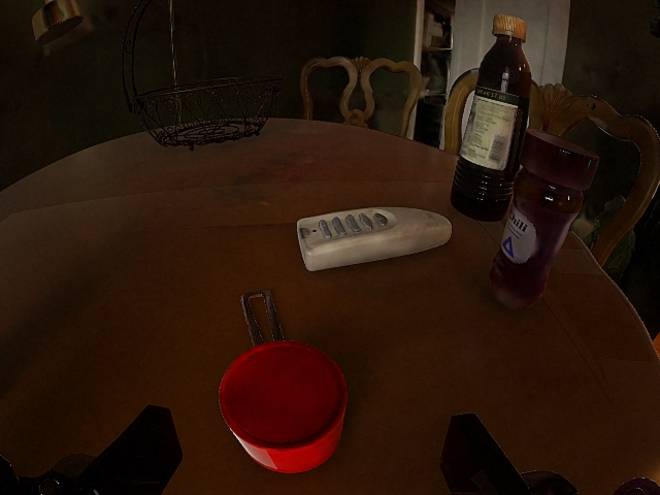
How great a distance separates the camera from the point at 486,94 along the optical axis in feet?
0.743

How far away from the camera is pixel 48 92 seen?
2.528ft

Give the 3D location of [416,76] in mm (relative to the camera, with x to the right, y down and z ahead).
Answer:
(303, -601, 916)

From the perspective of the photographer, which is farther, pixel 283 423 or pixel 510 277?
pixel 510 277

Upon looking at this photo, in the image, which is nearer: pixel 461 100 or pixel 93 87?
pixel 461 100

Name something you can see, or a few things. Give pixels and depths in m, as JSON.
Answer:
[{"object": "white remote control", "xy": [329, 246], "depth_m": 0.210}, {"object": "small dark jar", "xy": [531, 236], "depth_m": 0.151}, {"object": "lamp fixture", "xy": [72, 23], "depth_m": 0.606}, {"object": "wooden chair", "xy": [556, 101], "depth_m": 0.390}, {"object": "red round container", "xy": [259, 399], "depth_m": 0.100}, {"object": "dark sauce bottle", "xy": [504, 94], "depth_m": 0.214}]

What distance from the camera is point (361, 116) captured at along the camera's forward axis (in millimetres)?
1076

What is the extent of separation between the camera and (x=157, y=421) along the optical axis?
0.063 m

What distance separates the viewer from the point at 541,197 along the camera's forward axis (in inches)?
5.31

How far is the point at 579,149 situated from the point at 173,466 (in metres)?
0.236

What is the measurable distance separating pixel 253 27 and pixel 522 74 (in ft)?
5.707

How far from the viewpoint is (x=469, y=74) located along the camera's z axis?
0.531 metres

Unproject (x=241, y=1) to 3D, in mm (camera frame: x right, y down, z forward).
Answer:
(-492, -1373, 1242)

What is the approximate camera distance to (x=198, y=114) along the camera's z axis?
1.421m

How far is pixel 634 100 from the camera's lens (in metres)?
0.864

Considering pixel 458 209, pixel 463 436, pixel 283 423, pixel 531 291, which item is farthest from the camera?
pixel 458 209

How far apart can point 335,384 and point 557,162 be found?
15.1 centimetres

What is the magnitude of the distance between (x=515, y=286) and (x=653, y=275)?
0.997 meters
